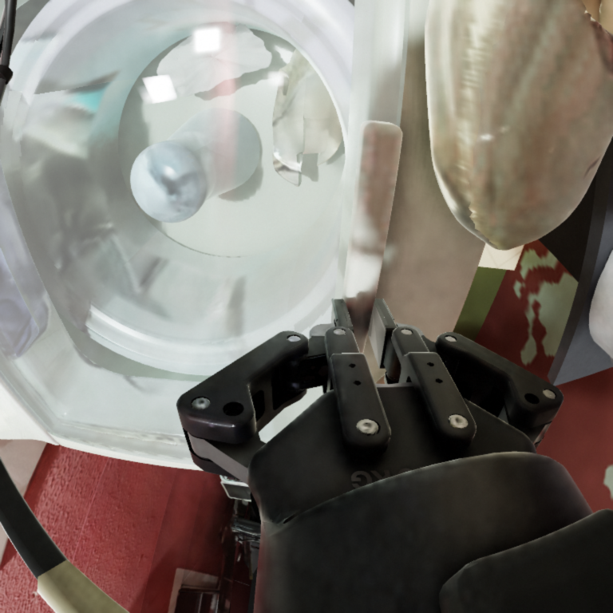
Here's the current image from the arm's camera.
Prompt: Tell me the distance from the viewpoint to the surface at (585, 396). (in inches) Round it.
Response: Depth: 27 inches.

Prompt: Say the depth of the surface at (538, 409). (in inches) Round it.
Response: It's 3 inches away.

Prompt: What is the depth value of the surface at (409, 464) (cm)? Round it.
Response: Approximately 7 centimeters.

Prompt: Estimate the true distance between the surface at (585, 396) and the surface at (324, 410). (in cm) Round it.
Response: approx 108 centimeters

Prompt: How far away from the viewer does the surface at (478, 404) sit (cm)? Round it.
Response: About 11 centimeters from the camera.

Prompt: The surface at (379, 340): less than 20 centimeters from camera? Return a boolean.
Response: true

